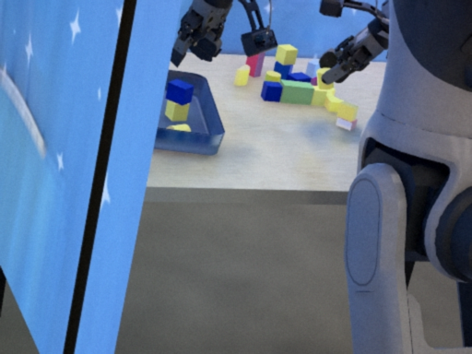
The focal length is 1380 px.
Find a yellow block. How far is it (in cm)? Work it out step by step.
Position in the image: (346, 107)
Edges: (338, 107), (356, 114)
Apparent size = sqrt((356 - 338)^2 + (114 - 107)^2) = 19 px
True size: about 3.5 cm
Distance from the camera = focal length * true size / apparent size = 1380 * 3.5 / 19 = 254.2 cm
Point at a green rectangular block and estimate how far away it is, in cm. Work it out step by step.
Position in the image: (291, 89)
Edges: (295, 104), (297, 81)
Apparent size = sqrt((297 - 295)^2 + (104 - 81)^2) = 23 px
True size: about 4.3 cm
Distance from the camera = focal length * true size / apparent size = 1380 * 4.3 / 23 = 258.0 cm
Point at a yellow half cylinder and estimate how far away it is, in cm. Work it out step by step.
Position in the image: (242, 74)
Edges: (239, 85), (244, 64)
Apparent size = sqrt((244 - 239)^2 + (85 - 64)^2) = 22 px
True size: about 4.1 cm
Distance from the camera = focal length * true size / apparent size = 1380 * 4.1 / 22 = 257.2 cm
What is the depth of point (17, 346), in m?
2.977
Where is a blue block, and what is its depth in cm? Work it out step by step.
Position in the image: (268, 88)
Edges: (261, 90), (281, 93)
Apparent size = sqrt((281 - 261)^2 + (93 - 90)^2) = 20 px
True size: about 3.7 cm
Distance from the camera = focal length * true size / apparent size = 1380 * 3.7 / 20 = 255.3 cm
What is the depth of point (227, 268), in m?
3.484
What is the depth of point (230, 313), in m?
3.282
